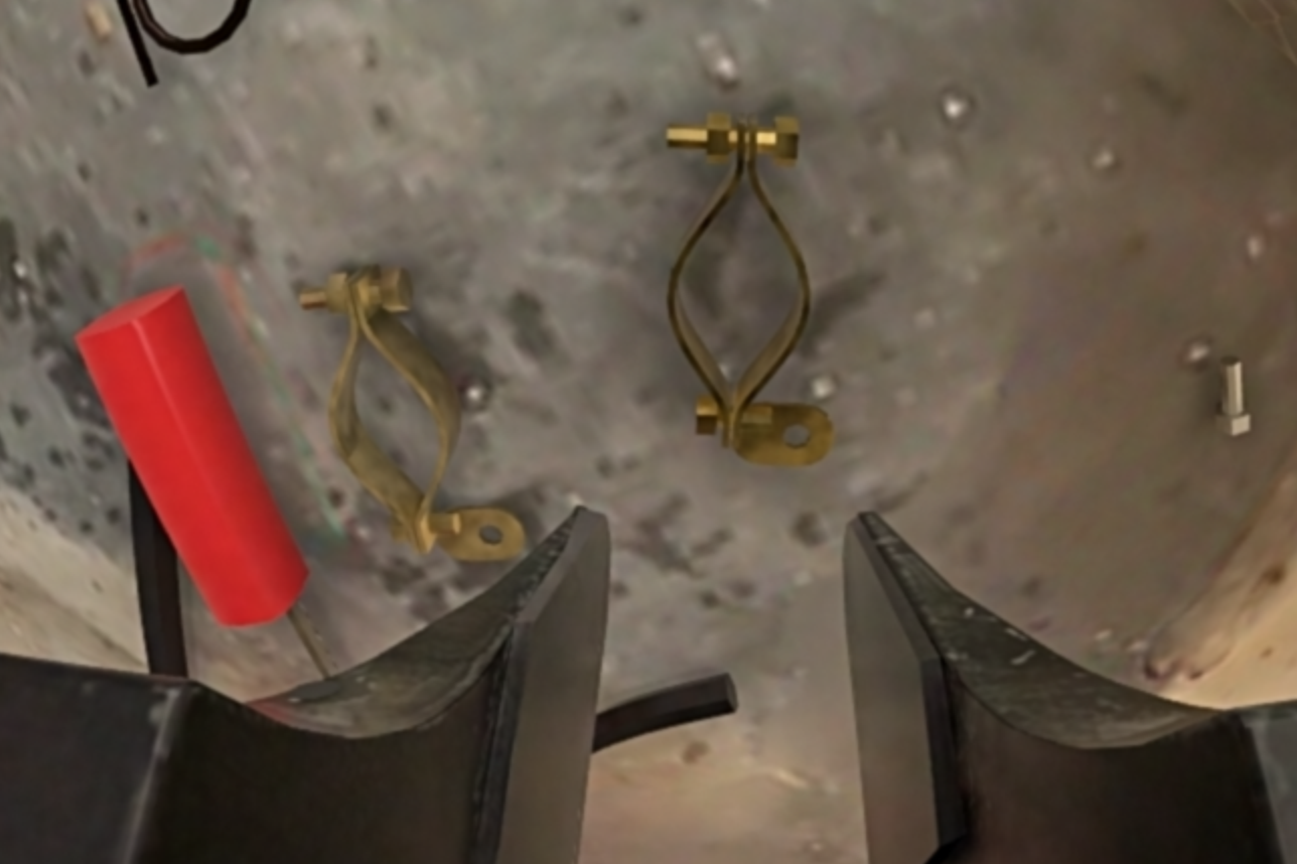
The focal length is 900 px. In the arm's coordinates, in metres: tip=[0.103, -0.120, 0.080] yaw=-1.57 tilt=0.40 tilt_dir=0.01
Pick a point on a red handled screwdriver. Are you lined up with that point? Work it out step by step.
Red handled screwdriver: at (125, 347)
Going straight down, the gripper lands at: (723, 406)
Offset right in the image ≈ -0.121 m
Offset up in the image ≈ 0.019 m
Image right, in the arm's axes = (cos(yaw), sin(yaw)) = (cos(-1.57), sin(-1.57)) = (0.001, -1.000)
Image up, in the arm's axes = (-sin(yaw), cos(yaw)) = (1.000, 0.001)
Move = offset right · image right + offset up · image up = -0.121 · (0.001, -1.000) + 0.019 · (1.000, 0.001) = (0.019, 0.121) m
Target = tip + move = (0.103, -0.120) + (0.019, 0.121) = (0.122, 0.001) m
Distance to move = √(0.019² + 0.121²) = 0.122 m
Lined up (within 0.02 m)? 0.122 ≥ 0.02, so no
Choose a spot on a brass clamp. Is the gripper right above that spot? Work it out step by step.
Brass clamp: at (373, 303)
Going straight down, the gripper lands at: (723, 406)
Offset right in the image ≈ -0.070 m
Offset up in the image ≈ 0.020 m
Image right, in the arm's axes = (cos(yaw), sin(yaw)) = (cos(-1.57), sin(-1.57)) = (0.001, -1.000)
Image up, in the arm's axes = (-sin(yaw), cos(yaw)) = (1.000, 0.001)
Move = offset right · image right + offset up · image up = -0.070 · (0.001, -1.000) + 0.020 · (1.000, 0.001) = (0.020, 0.070) m
Target = tip + move = (0.103, -0.120) + (0.020, 0.070) = (0.123, -0.050) m
Distance to move = √(0.020² + 0.070²) = 0.073 m
Lined up (within 0.02 m)? 0.073 ≥ 0.02, so no
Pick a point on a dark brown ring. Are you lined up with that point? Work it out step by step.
Dark brown ring: at (242, 3)
Going straight down, the gripper lands at: (723, 406)
Offset right in the image ≈ -0.092 m
Offset up in the image ≈ 0.083 m
Image right, in the arm's axes = (cos(yaw), sin(yaw)) = (cos(-1.57), sin(-1.57)) = (0.001, -1.000)
Image up, in the arm's axes = (-sin(yaw), cos(yaw)) = (1.000, 0.001)
Move = offset right · image right + offset up · image up = -0.092 · (0.001, -1.000) + 0.083 · (1.000, 0.001) = (0.083, 0.092) m
Target = tip + move = (0.103, -0.120) + (0.083, 0.092) = (0.186, -0.028) m
Distance to move = √(0.083² + 0.092²) = 0.124 m
Lined up (within 0.02 m)? 0.124 ≥ 0.02, so no
